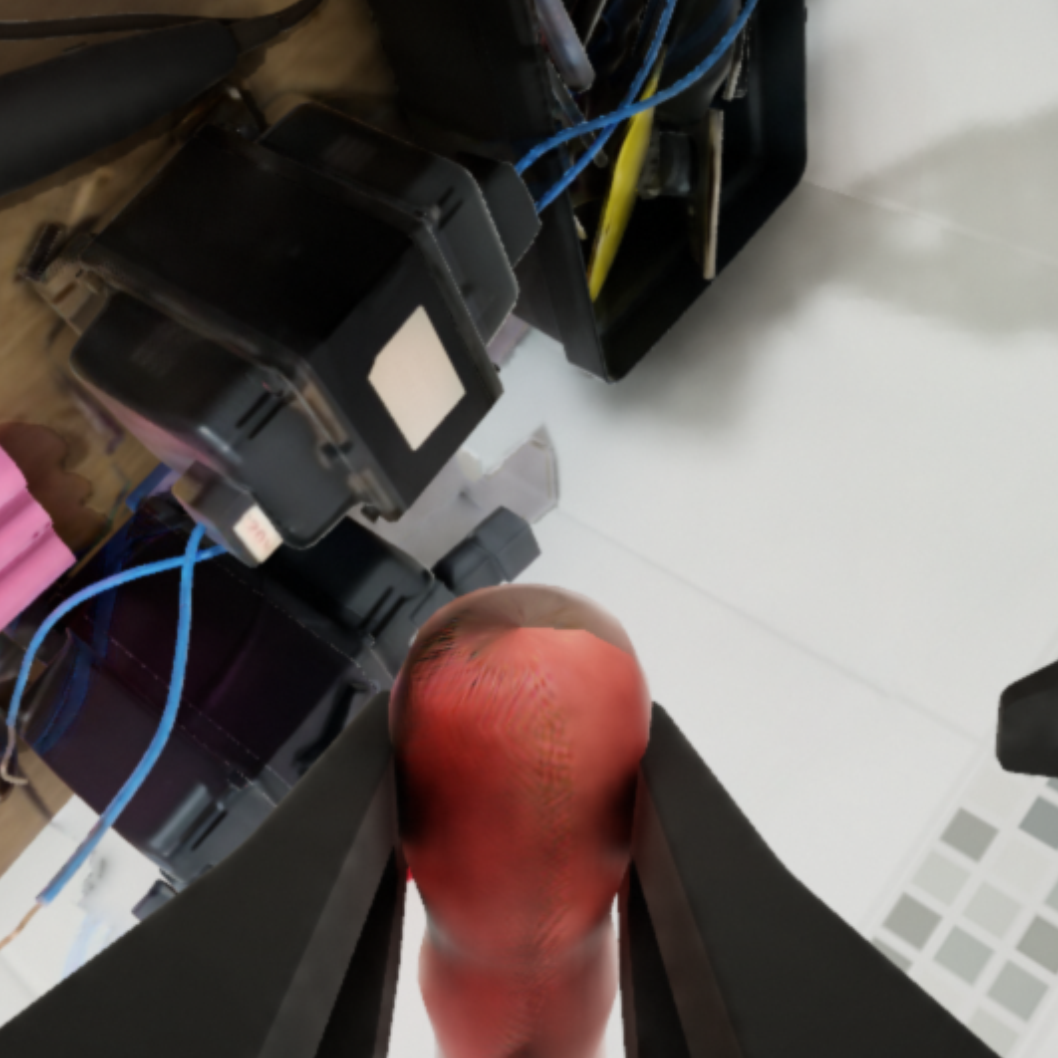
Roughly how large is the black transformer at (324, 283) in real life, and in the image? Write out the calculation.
Real size ≈ 14.3 cm
Edge pixels: (161, 461), (441, 157)
Size in the image = √((441 − 161)² + (461 − 157)²) = 413 px
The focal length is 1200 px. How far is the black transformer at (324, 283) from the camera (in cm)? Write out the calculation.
Depth = focal length × real size ÷ size in the image = 1200 × 14.3 ÷ 413 = 41.5 cm
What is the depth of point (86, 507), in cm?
48.8
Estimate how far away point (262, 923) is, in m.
0.072
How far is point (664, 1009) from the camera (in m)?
0.100
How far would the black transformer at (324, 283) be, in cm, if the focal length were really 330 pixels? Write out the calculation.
Depth = focal length × real size ÷ size in the image = 330 × 14.3 ÷ 413 = 11.4 cm
